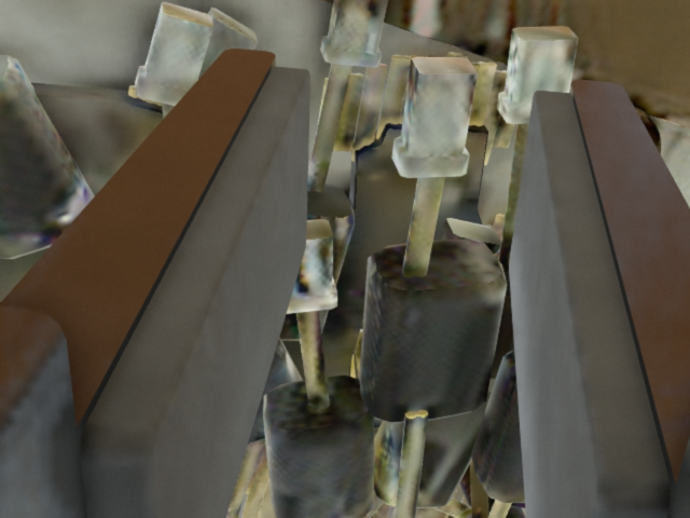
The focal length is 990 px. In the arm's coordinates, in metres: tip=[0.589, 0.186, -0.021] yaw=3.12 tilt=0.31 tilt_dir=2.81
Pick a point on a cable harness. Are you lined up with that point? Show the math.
Cable harness: at (433, 378)
Spot straight below the gripper: above the picture
Error right in the picture ≈ 0.009 m
Error up in the picture ≈ -0.037 m
Picture right, in the arm's axes = (cos(yaw), sin(yaw)) = (cos(3.12), sin(3.12)) = (-1.000, 0.022)
Picture up, in the arm's axes = (-sin(yaw), cos(yaw)) = (-0.022, -1.000)
Move = error right · picture right + error up · picture up = 0.009 · (-1.000, 0.022) + (-0.037) · (-0.022, -1.000) = (-0.008, 0.037) m
Goal = tip + move = (0.589, 0.186) + (-0.008, 0.037) = (0.581, 0.223) m
Length of the move = √((-0.008)² + 0.037²) = 0.038 m
Lined up (within 0.02 m)? 0.038 ≥ 0.02, so no
